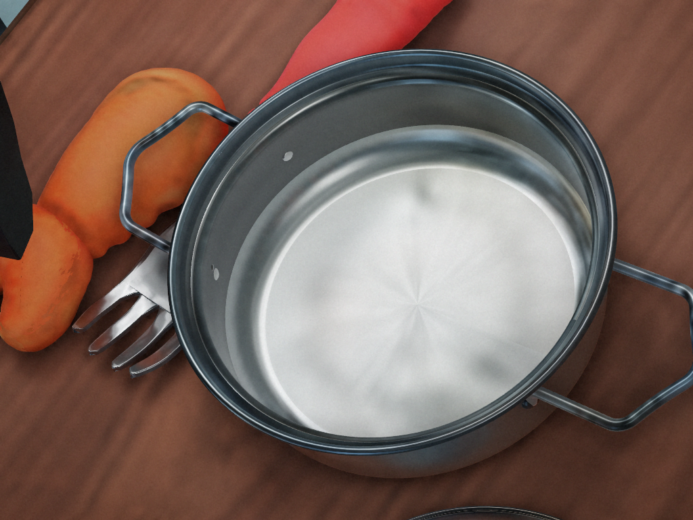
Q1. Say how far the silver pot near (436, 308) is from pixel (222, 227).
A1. Around 52 millimeters.

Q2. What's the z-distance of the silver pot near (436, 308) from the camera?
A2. Around 484 millimeters.

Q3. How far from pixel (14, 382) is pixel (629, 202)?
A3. Around 152 millimeters.

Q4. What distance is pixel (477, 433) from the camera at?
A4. Around 448 millimeters.

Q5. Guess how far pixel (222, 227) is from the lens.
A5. Around 486 millimeters.

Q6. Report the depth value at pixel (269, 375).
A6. Around 487 millimeters.

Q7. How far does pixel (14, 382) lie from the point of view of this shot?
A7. Around 505 millimeters.

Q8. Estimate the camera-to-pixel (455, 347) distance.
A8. Around 478 millimeters.

